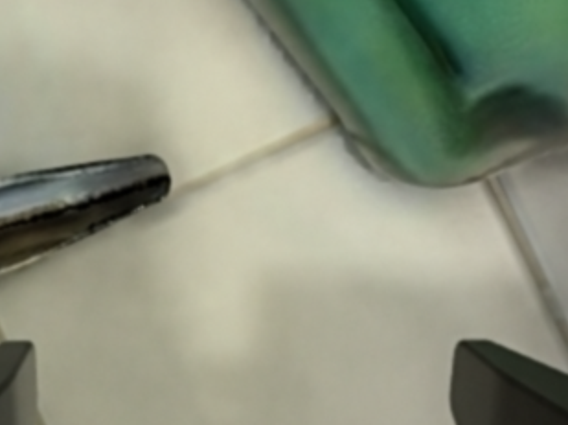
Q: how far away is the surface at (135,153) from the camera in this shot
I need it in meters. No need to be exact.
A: 0.17
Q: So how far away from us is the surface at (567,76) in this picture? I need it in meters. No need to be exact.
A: 0.16
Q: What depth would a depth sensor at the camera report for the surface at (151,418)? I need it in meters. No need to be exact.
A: 0.18
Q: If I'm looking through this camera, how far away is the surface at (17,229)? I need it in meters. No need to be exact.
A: 0.17
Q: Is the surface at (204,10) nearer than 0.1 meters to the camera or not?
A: no
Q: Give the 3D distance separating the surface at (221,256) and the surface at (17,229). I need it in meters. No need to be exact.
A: 0.04
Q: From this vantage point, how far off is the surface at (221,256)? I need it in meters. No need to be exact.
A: 0.17
